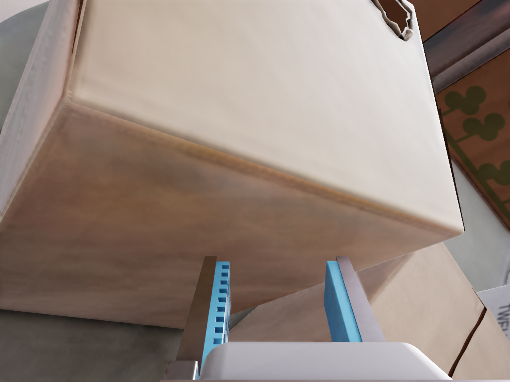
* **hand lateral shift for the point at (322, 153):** Right by 1.3 cm.
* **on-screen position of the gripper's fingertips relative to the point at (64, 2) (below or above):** Below.
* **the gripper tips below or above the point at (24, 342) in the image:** Above.
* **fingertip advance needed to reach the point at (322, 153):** 0.8 cm.
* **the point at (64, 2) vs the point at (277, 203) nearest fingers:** The point at (277, 203).
